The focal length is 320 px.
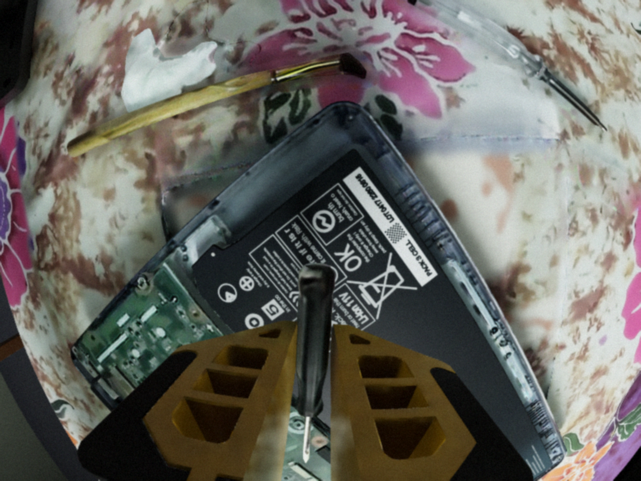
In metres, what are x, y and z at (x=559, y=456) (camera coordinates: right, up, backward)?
(0.185, -0.167, -0.156)

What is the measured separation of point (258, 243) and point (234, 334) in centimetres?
5.2

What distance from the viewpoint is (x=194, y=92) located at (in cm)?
13.2

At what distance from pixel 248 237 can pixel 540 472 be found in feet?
0.83

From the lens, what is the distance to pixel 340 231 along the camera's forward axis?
0.12 meters

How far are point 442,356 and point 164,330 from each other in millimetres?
129

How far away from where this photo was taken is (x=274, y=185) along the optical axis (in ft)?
0.42

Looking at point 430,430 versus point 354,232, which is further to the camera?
point 354,232

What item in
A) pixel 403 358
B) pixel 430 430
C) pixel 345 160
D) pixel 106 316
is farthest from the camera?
pixel 106 316

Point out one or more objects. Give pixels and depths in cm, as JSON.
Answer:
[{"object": "crumpled white tissue", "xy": [152, 85], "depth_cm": 13.3}, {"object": "black handled screwdriver", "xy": [313, 326], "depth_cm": 8.6}, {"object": "clear screwdriver", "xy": [471, 21], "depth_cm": 11.5}, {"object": "wooden handled paintbrush", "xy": [80, 142], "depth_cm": 13.6}]

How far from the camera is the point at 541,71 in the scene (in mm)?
119

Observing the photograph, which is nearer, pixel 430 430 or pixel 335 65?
pixel 430 430

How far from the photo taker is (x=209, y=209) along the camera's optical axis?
0.13 metres

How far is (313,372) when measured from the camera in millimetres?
88

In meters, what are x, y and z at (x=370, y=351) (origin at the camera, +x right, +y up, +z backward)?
(0.012, -0.027, -0.072)

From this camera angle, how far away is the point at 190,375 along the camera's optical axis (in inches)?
2.18

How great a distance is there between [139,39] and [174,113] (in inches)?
2.30

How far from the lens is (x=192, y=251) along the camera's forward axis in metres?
0.13
